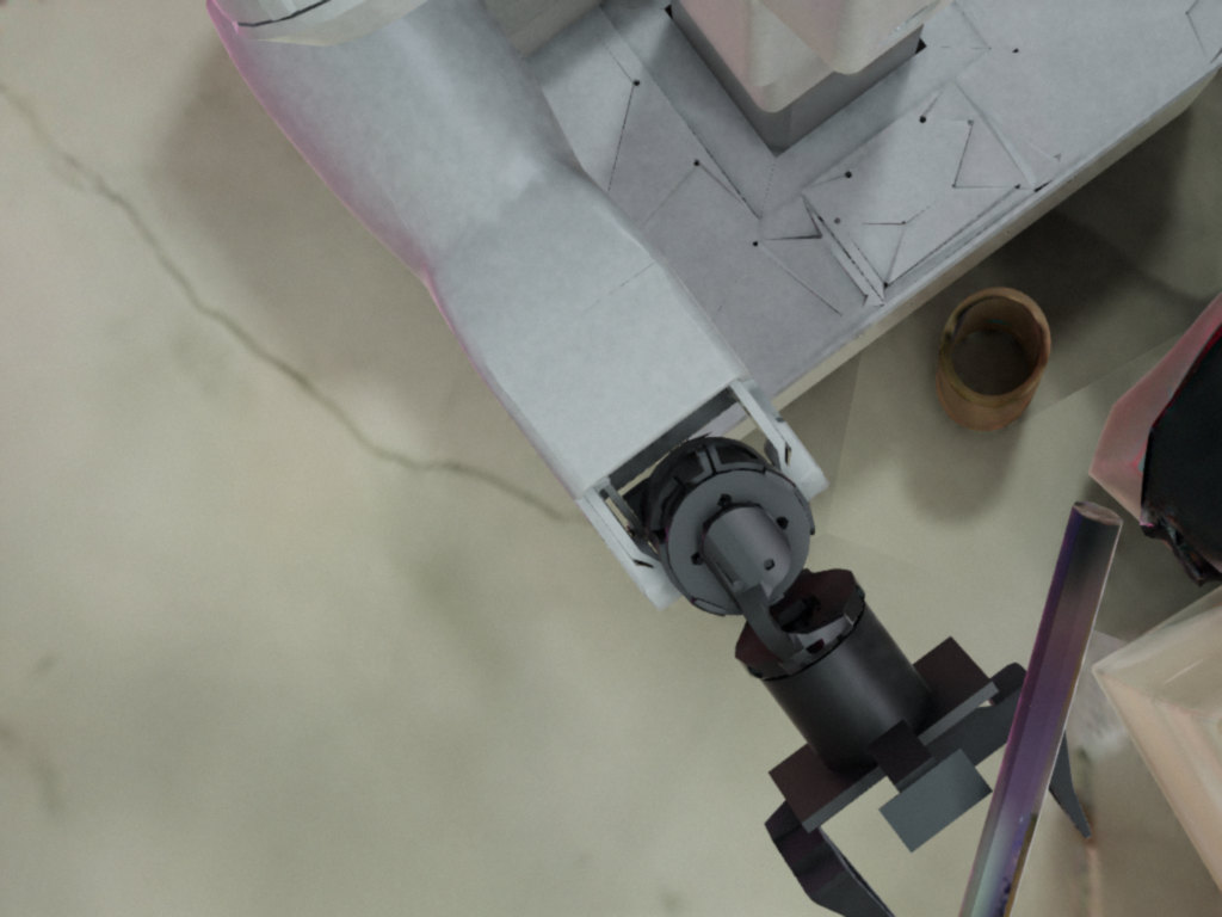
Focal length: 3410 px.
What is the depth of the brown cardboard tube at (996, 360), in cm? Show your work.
Physical size ≈ 7.2 cm
Edges: (941, 342), (1042, 376)
Apparent size = √((1042 − 941)² + (376 − 342)²) = 107 px
Depth = focal length × physical size ÷ apparent size = 3410 × 7.2 ÷ 107 = 229.5 cm
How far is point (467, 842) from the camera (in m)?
2.45
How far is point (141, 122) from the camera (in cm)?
248.2
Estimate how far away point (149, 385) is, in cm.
247.3
